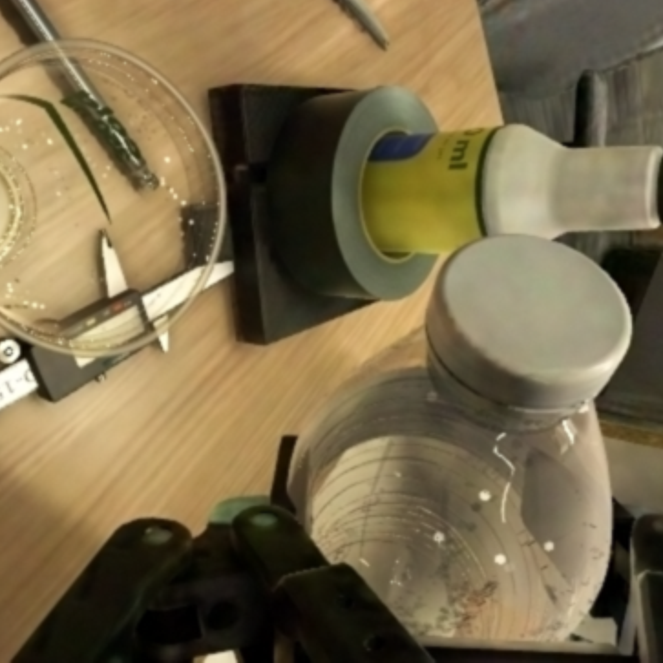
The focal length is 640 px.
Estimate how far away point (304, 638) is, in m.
0.09
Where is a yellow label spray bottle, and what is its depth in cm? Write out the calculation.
Position in the image: (541, 174)
Edges: (361, 199), (657, 173)
Size in the image = sqrt((657 - 361)^2 + (199 - 173)^2) = 297 px
Real size: about 14.4 cm
Depth = focal length * real size / size in the image = 640 * 14.4 / 297 = 31.0 cm
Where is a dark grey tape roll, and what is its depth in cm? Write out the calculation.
Position in the image: (302, 212)
Edges: (353, 91), (353, 297)
Size in the image = 297 - 91 = 206 px
Real size: about 11.5 cm
Depth = focal length * real size / size in the image = 640 * 11.5 / 206 = 35.7 cm
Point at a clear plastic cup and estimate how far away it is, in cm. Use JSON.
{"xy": [17, 210], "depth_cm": 28.1}
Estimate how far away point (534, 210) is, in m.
0.31
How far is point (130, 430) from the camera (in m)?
0.34
